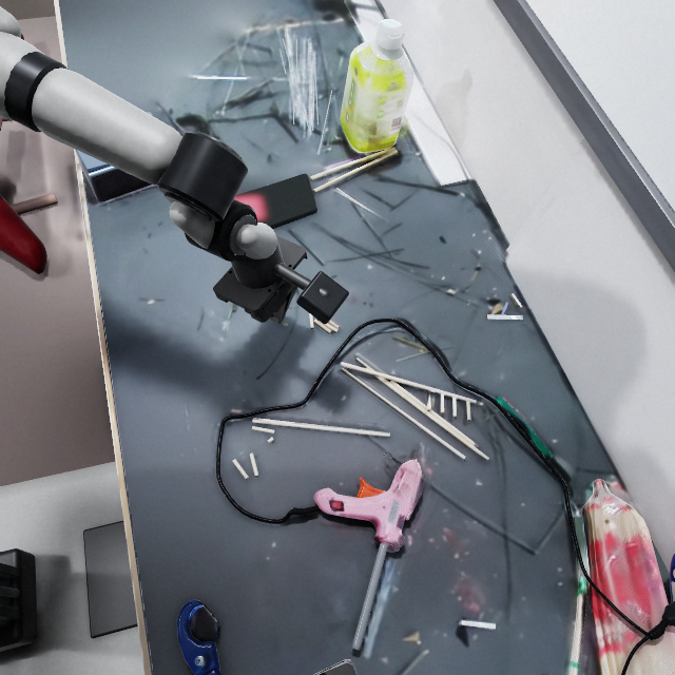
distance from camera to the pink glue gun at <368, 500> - 26.5 in
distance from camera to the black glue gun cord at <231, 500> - 26.7 in
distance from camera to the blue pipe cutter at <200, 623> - 24.1 in
